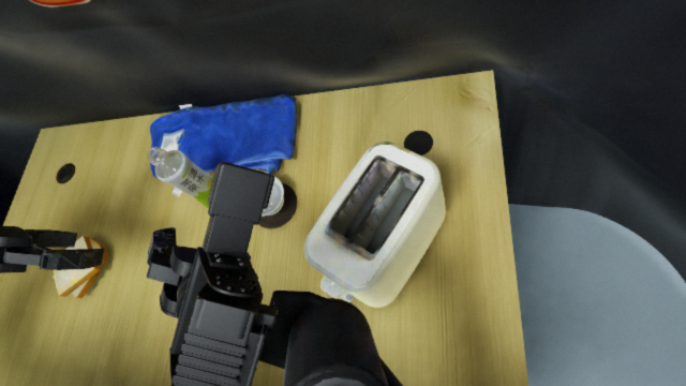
camera to the water bottle at <191, 183> distance pls
747 millimeters from the camera.
Could you check which is nearer to the camera, the cream toaster at <386, 246> or the bread slice at <88, 283>?
Going with the cream toaster.
Is the surface at <393, 383> at a shallower depth than the surface at <73, 337>? Yes or no?
yes
Which is farther from the spot the photo was taken from, the surface at <621, 300> or the surface at <254, 303>?
The more distant is the surface at <621, 300>.
If you measured from the camera, how much farther would the surface at <143, 253> be than the surface at <223, 383>?
by 602 millimeters
I'd like to know the distance between the water bottle at <191, 183> and the cream toaster at <386, 246>.
399 millimeters
